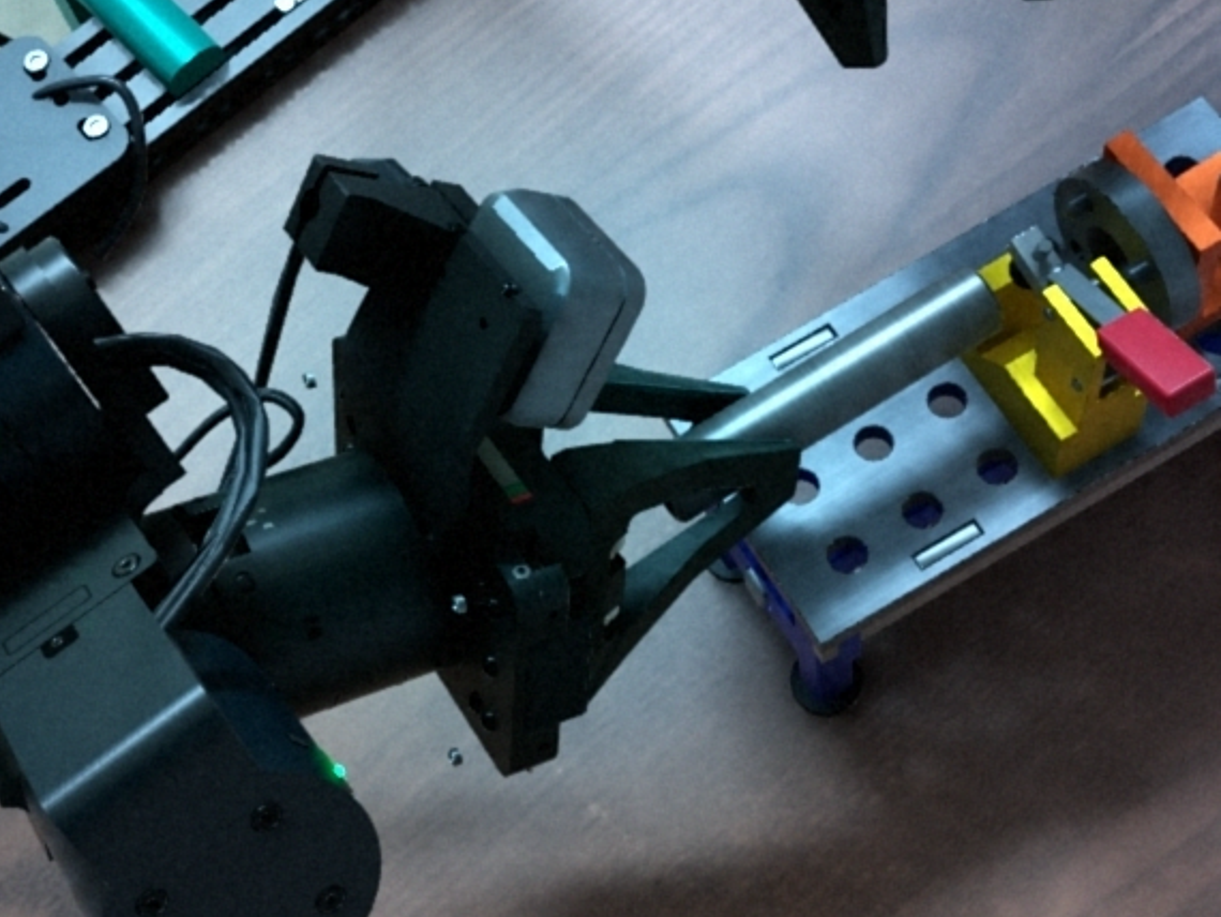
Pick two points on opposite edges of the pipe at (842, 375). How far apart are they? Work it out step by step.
Real size ≈ 2.0 cm
Edge pixels: (825, 347), (865, 413)
Size in pixels = √((865 - 825)² + (413 - 347)²) = 77 px
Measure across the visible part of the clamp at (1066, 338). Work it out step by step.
Real size ≈ 5.9 cm
Edge pixels: (1003, 255), (1137, 430)
Size in pixels = √((1137 - 1003)² + (430 - 255)²) = 220 px
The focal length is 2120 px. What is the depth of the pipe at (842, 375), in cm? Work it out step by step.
Depth = focal length × real size / size in pixels = 2120 × 2.0 / 77 = 55.1 cm
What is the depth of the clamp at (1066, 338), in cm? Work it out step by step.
Depth = focal length × real size / size in pixels = 2120 × 5.9 / 220 = 56.9 cm
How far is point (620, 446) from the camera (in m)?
0.502
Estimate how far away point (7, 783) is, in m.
0.441
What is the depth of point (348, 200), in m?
0.450
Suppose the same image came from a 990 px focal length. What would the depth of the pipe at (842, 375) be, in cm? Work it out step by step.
Depth = focal length × real size / size in pixels = 990 × 2.0 / 77 = 25.7 cm
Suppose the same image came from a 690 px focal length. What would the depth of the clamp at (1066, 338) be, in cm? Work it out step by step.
Depth = focal length × real size / size in pixels = 690 × 5.9 / 220 = 18.5 cm
